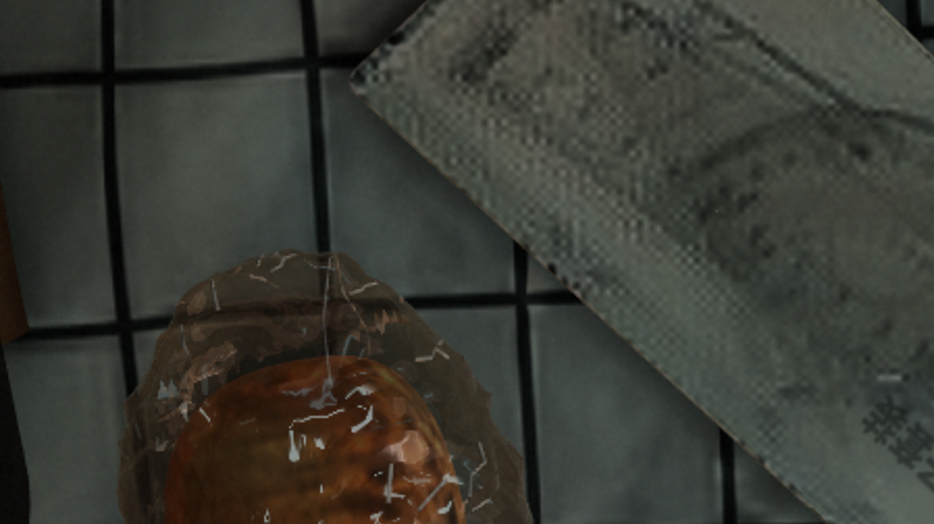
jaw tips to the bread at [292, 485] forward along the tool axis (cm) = 16
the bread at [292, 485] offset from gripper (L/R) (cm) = 6 to the left
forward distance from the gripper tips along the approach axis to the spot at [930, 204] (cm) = 21
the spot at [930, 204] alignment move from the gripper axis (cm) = 5 to the right and 11 down
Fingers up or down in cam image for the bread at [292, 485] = down
